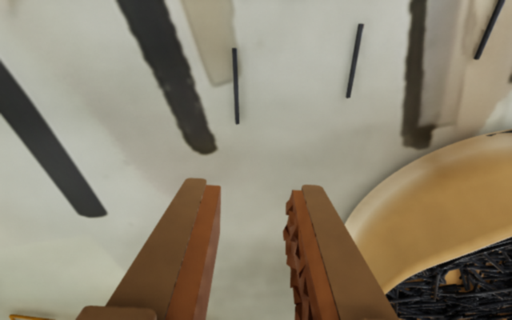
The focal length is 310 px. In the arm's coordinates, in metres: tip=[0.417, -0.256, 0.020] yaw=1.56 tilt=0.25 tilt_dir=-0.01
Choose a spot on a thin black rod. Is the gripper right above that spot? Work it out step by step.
Thin black rod: pixel (493, 18)
Where the gripper would land: (255, 95)
Error right in the image ~ 0.069 m
Error up in the image ~ 0.031 m
Image right, in the arm's axes = (cos(yaw), sin(yaw)) = (cos(1.56), sin(1.56)) = (0.011, 1.000)
Image up, in the arm's axes = (-sin(yaw), cos(yaw)) = (-1.000, 0.011)
Move = error right * image right + error up * image up = 0.069 * (0.011, 1.000) + 0.031 * (-1.000, 0.011) = (-0.030, 0.069) m
Target = tip + move = (0.417, -0.256) + (-0.030, 0.069) = (0.387, -0.187) m
Length of the move = sqrt((-0.030)**2 + 0.069**2) = 0.075 m
Lined up (within 0.02 m)? 0.075 >= 0.02, so no
